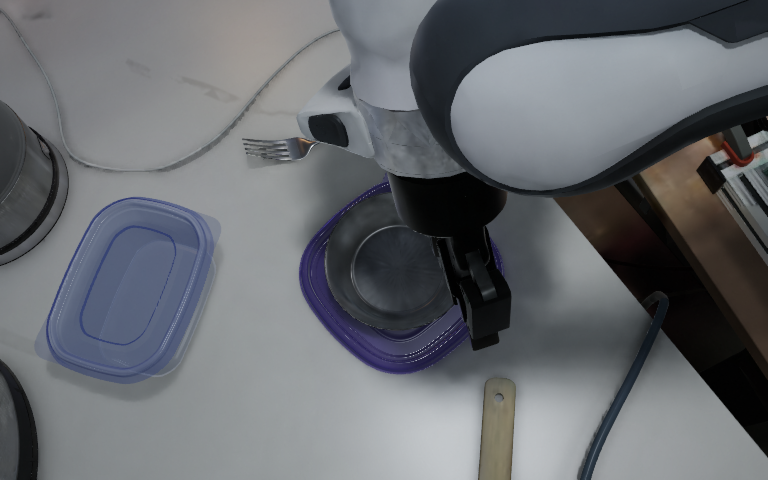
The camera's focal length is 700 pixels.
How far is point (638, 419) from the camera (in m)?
0.598
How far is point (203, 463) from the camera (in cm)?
60.8
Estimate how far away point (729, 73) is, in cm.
22.3
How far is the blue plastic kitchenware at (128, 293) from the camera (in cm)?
58.6
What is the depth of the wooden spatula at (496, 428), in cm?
61.0
